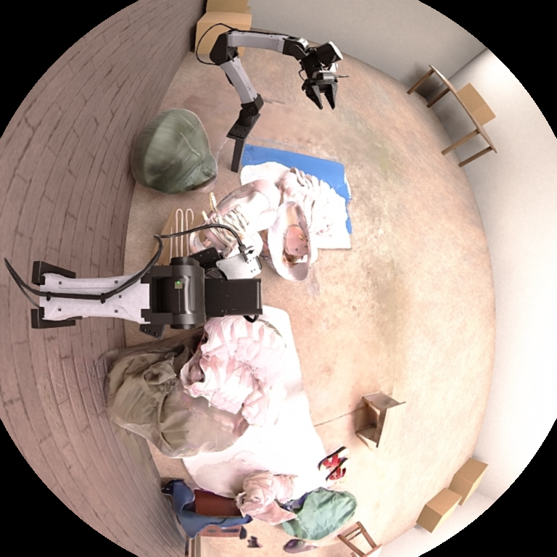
How much distance separates the camera from the hollow oval shell located at <291, 216> (cm)? Return JSON.
Answer: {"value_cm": 66.9}
What's the depth to the spot at <180, 326> (cm)? Return JSON.
Answer: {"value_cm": 22.6}
Please give distance of the green sack located at <185, 158> from the hollow oval shell located at <291, 216>. Answer in cm. Return JSON.
Answer: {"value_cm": 54.3}
Find the depth of the green sack located at <185, 158>. Answer in cm. Return JSON.
Answer: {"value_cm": 75.2}
between the spot at <252, 492> and the spot at <71, 331> which is further from camera
Return JSON.
Answer: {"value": "spot at <252, 492>"}
Could you estimate how far the spot at <259, 420> is from the camera (cm)? Return JSON.
Answer: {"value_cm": 58.4}
Is the spot at <402, 226> or is the spot at <90, 378> the farther one from the camera? Return JSON.
Answer: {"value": "spot at <402, 226>"}
